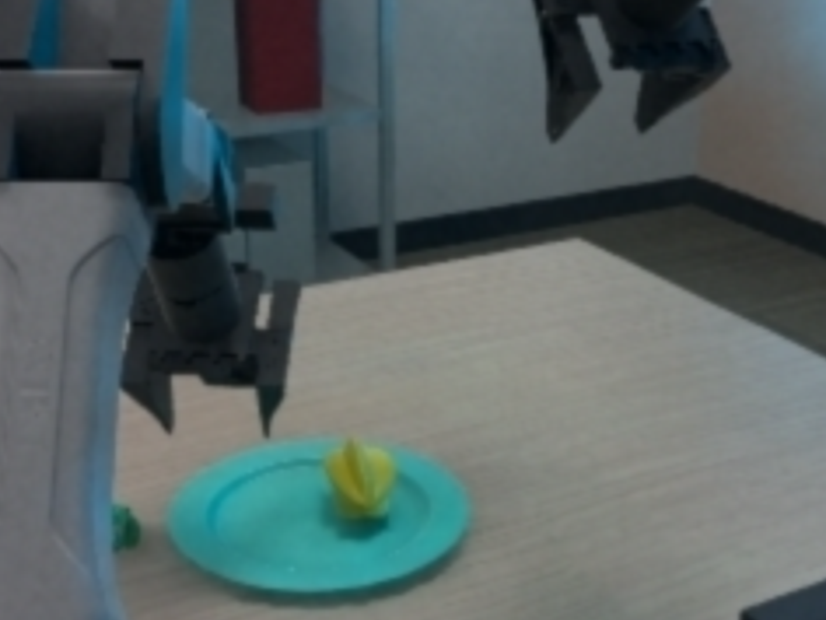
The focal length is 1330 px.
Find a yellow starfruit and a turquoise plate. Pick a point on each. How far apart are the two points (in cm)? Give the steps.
Yellow starfruit: pixel (355, 467), depth ≈ 107.4 cm
Turquoise plate: pixel (285, 530), depth ≈ 107.6 cm
Offset in the image plane ≈ 7.6 cm
Depth offset = 107.6 − 107.4 = 0.2 cm
Total distance = √(offset in the image plane² + depth offset²) = √(7.6² + 0.2²) = 7.6 cm
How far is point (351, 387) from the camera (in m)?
1.347
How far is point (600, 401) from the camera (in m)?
1.324
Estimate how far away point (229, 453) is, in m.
1.212
